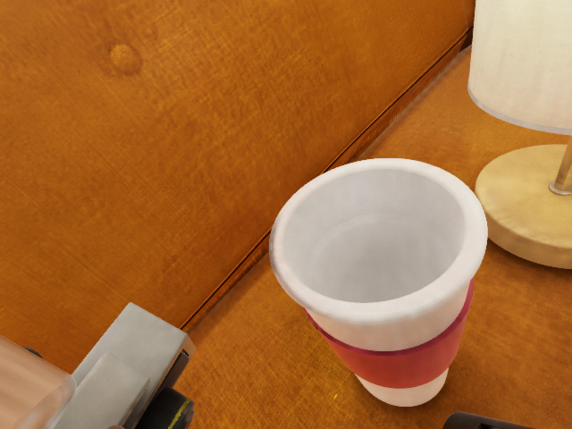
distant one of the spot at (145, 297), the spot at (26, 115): spot at (145, 297)
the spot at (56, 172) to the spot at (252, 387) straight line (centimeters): 22.9
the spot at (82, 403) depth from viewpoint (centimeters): 7.5
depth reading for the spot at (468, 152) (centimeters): 35.3
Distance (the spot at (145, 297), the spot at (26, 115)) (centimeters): 17.0
